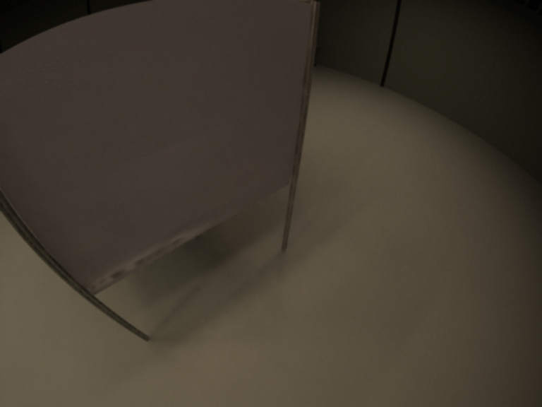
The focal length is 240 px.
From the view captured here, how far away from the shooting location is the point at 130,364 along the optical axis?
1.136 m

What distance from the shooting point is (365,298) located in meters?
1.608

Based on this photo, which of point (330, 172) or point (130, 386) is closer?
point (130, 386)

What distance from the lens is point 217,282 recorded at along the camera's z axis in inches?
65.49

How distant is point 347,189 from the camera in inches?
97.82

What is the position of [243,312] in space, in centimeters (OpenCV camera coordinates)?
(-19.1, 74.9, 151.4)

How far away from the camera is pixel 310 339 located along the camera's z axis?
1392 millimetres

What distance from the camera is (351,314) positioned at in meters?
1.521

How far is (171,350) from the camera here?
1263 mm

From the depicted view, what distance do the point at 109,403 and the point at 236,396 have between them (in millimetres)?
879

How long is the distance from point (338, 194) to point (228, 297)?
4.962 feet

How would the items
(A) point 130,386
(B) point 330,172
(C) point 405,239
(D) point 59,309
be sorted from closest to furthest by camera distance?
(A) point 130,386, (D) point 59,309, (C) point 405,239, (B) point 330,172

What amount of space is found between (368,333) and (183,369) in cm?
126.1

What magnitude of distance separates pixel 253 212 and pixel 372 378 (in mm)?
1690

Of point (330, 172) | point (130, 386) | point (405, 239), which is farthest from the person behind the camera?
point (330, 172)

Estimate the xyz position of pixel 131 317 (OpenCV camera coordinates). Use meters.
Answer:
(-1.007, 0.824, 1.382)

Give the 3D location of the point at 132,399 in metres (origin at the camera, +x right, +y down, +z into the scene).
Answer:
(-0.883, 1.247, 0.966)

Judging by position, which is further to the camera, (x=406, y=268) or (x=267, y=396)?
(x=406, y=268)

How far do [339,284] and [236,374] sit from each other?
3.243 feet

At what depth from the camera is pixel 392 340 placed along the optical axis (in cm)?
135.7

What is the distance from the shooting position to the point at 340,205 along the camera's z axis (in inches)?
90.60

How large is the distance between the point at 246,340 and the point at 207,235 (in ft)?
3.077

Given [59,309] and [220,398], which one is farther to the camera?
[59,309]
